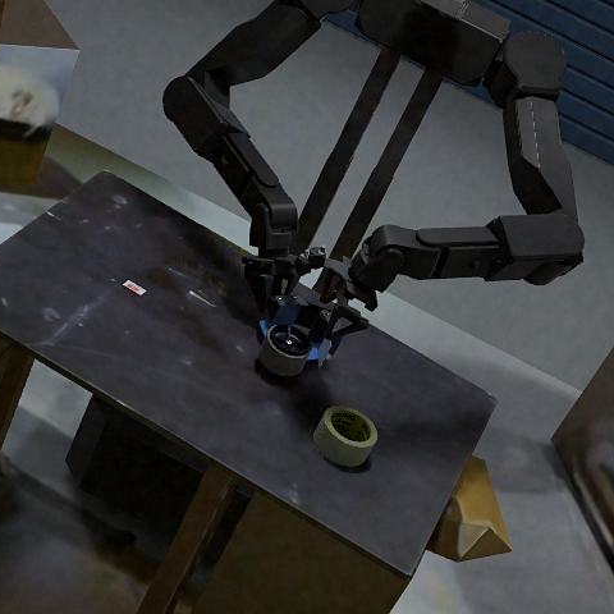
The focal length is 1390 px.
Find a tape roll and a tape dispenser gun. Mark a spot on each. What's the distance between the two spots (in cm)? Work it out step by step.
Tape roll: at (362, 438), depth ≈ 241.2 cm
Tape dispenser gun: at (292, 314), depth ≈ 254.3 cm
Gap across the image ≈ 24.7 cm
Depth gap = 254.3 − 241.2 = 13.1 cm
Total distance = √(gap across the image² + depth gap²) = √(24.7² + 13.1²) = 28.0 cm
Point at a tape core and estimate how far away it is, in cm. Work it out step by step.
Location: (284, 365)
Opposite edges: (262, 344), (304, 364)
Size in the image = √((304 − 262)² + (364 − 344)²) = 47 px
Physical size ≈ 8.2 cm
Depth = focal length × physical size / size in the image = 1390 × 8.2 / 47 = 242.5 cm
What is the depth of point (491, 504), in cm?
249.3
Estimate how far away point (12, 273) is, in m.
2.433
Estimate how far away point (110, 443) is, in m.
3.041
